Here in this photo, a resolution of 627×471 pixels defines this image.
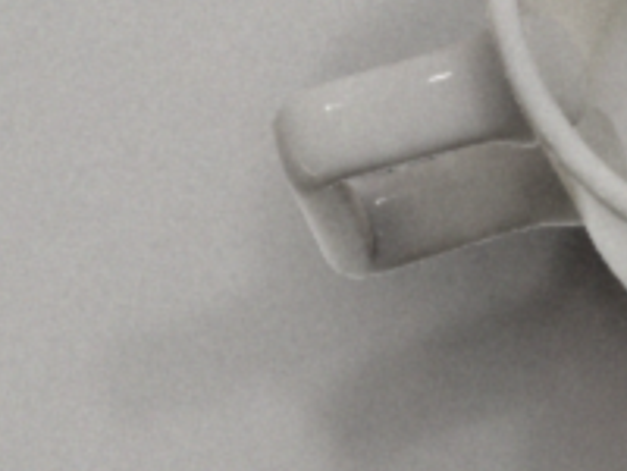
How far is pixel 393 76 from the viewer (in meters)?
0.619

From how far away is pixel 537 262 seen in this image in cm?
69.2

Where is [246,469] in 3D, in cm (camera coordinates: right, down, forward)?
(-1.0, 3.5, 68.6)

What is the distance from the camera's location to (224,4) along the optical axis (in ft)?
2.322

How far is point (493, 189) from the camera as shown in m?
0.663

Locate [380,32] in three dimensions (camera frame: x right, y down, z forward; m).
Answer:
(0.010, -0.031, 0.705)

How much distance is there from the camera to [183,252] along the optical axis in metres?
0.697

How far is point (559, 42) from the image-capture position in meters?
0.622

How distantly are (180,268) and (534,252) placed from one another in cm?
5.4

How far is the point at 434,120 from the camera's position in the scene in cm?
61.7

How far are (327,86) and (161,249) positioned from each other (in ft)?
0.278

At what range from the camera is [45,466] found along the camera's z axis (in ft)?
2.258

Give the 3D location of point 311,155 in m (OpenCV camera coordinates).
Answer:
(0.000, -0.011, 0.616)

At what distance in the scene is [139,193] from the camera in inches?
27.55

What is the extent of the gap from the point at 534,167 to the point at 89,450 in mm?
82

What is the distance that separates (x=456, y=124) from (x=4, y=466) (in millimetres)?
109
